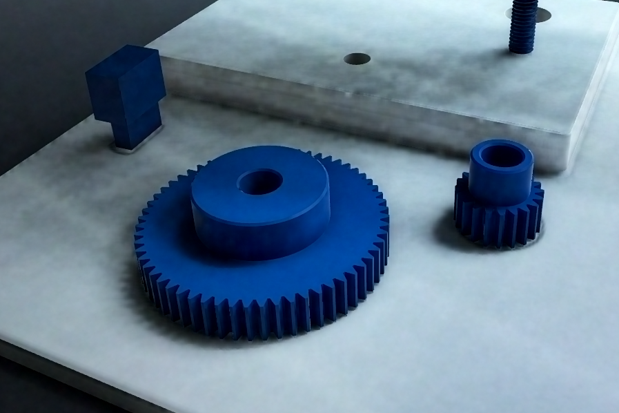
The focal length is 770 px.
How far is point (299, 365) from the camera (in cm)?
16.1
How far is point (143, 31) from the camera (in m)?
0.336
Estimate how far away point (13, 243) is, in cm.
20.0
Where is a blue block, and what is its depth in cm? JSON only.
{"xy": [115, 92], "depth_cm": 22.6}
